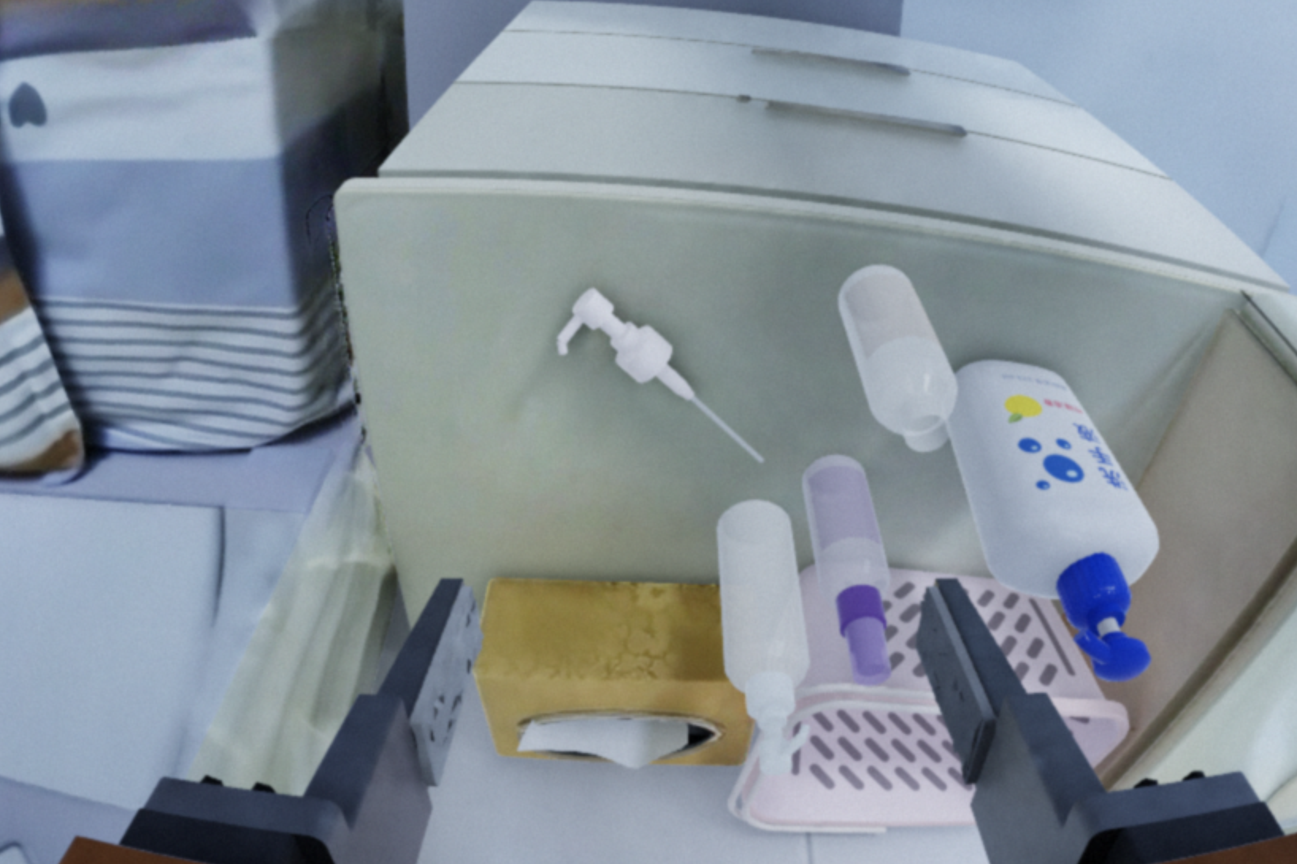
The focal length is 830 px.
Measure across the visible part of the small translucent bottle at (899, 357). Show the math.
Physical size ≈ 3.8 cm
Endpoints: (859, 375), (938, 341)
Size in pixels = √((938 − 859)² + (375 − 341)²) = 86 px
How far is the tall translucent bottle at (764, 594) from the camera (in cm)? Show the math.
Physical size ≈ 4.4 cm
Endpoints: (721, 598), (800, 591)
Size in pixels = √((800 − 721)² + (598 − 591)²) = 79 px
Distance = focal length × physical size / size in pixels = 830 × 4.4 / 79 = 46.2 cm
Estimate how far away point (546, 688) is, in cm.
50.0
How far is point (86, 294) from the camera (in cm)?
50.2
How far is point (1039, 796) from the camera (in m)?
0.100
